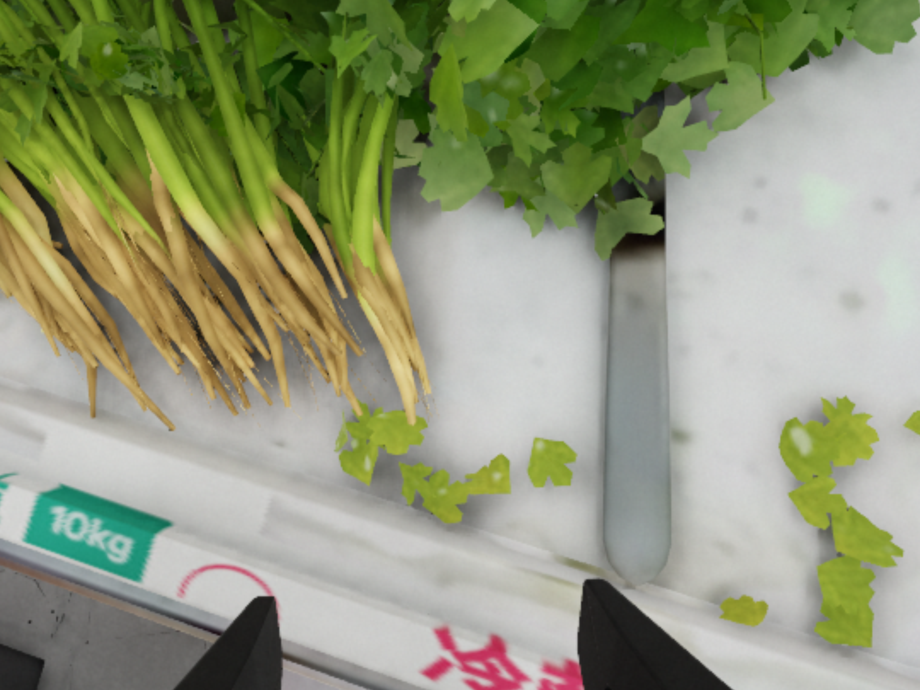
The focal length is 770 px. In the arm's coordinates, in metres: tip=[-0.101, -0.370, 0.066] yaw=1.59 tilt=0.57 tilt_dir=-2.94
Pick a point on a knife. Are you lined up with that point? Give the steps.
Knife: at (648, 523)
Where the gripper would land: (460, 526)
Error right in the picture ~ 0.052 m
Error up in the picture ~ 0.001 m
Picture right, in the arm's axes = (cos(yaw), sin(yaw)) = (cos(1.59), sin(1.59)) = (-0.019, 1.000)
Picture up, in the arm's axes = (-sin(yaw), cos(yaw)) = (-1.000, -0.019)
Move = error right * picture right + error up * picture up = 0.052 * (-0.019, 1.000) + 0.001 * (-1.000, -0.019) = (-0.002, 0.052) m
Target = tip + move = (-0.101, -0.370) + (-0.002, 0.052) = (-0.103, -0.318) m
Distance to move = sqrt((-0.002)**2 + 0.052**2) = 0.052 m
Lined up (within 0.02 m)? 0.052 >= 0.02, so no
